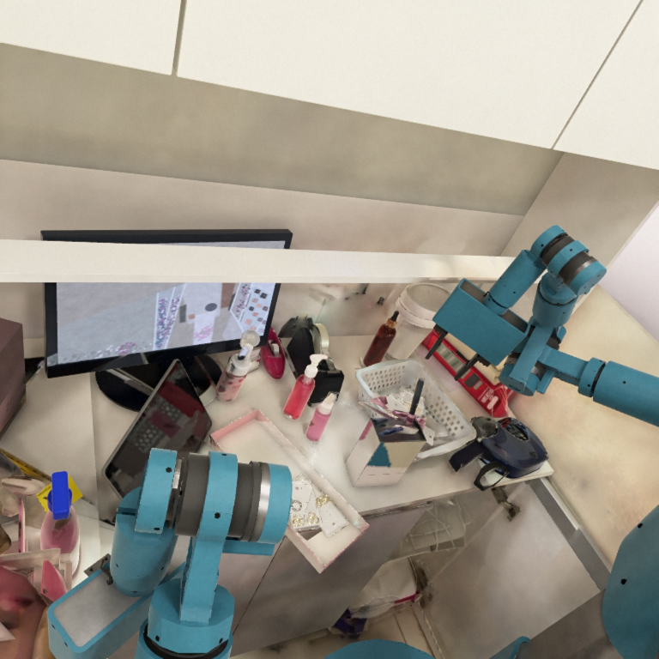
Which is closer: the white basket at (412, 363), the shallow open box at (256, 433)? Answer: The shallow open box.
What's the depth to the mirrored organiser box at (372, 465)? Answer: Approximately 41.0 inches.
Which is farther out, pixel (61, 159) or pixel (218, 434)? Answer: Pixel (218, 434).
Compute the norm of the vector from the mirrored organiser box at (372, 465) to the shallow open box at (256, 433). Answer: Approximately 9.5 inches.
What's farther from the viewpoint: pixel (65, 106) or pixel (442, 295)? Answer: Pixel (442, 295).
